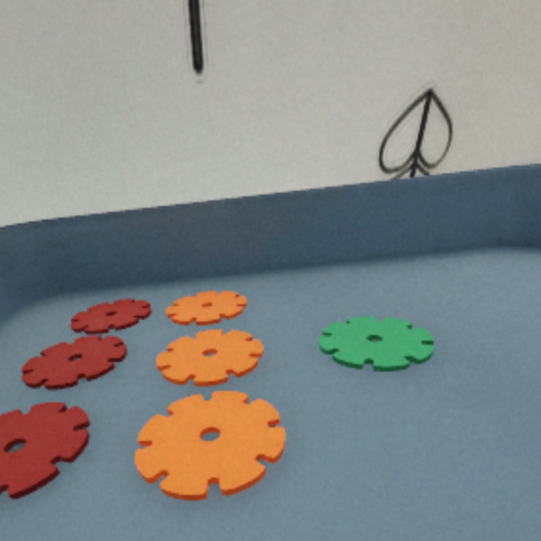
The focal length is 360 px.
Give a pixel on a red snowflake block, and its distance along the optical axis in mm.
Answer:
(99, 314), 148 mm

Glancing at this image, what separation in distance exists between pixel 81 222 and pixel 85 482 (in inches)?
5.70

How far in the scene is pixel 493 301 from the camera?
0.450ft

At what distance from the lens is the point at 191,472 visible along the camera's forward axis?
61 millimetres

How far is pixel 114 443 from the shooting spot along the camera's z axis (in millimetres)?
73

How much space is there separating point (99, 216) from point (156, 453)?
142mm

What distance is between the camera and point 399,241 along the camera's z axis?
0.193 meters

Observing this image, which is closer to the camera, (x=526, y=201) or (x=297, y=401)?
(x=297, y=401)

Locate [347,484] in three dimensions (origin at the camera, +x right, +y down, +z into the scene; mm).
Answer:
(14, 40, 59)

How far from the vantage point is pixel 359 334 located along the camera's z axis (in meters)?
0.115

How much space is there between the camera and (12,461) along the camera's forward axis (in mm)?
66

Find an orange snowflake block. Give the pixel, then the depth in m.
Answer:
(189, 480), 0.059 m

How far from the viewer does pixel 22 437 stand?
74 millimetres

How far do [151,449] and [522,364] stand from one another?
96mm

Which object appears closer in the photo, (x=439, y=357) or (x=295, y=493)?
(x=295, y=493)

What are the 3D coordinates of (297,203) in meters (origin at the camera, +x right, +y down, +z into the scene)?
(0.011, -0.027, 0.189)

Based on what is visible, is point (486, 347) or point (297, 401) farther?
point (486, 347)

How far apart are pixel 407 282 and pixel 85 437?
13.9 cm

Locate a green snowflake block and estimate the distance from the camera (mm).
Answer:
(418, 349), 103 mm

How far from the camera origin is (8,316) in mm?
153
